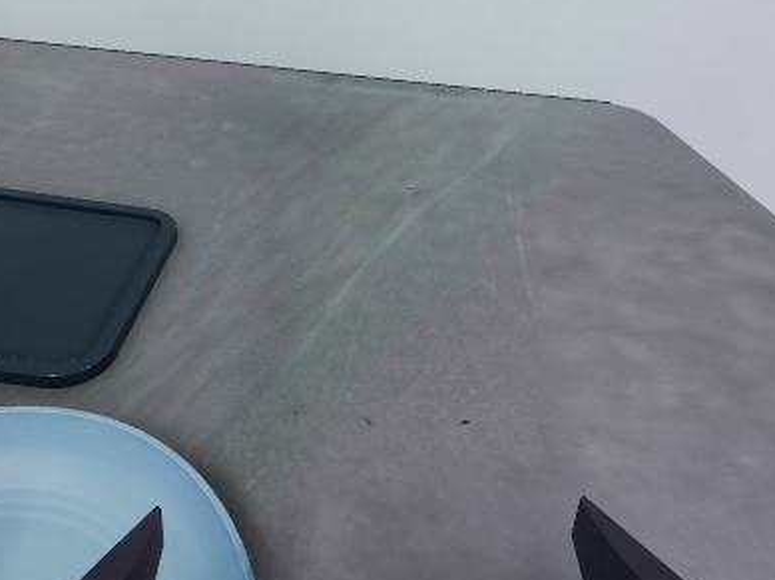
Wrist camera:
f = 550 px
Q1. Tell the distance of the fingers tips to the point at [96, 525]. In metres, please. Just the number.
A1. 0.149

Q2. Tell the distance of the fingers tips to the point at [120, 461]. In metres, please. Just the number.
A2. 0.147

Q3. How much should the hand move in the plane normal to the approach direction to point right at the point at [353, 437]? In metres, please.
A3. 0.003 right; 0.088 down

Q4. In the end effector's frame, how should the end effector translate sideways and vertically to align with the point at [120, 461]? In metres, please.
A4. 0.095 left; 0.068 down

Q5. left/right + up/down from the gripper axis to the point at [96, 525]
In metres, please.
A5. 0.100 left; 0.083 down

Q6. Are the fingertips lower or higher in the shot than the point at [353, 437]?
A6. lower

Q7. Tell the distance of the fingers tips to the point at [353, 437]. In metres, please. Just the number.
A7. 0.155

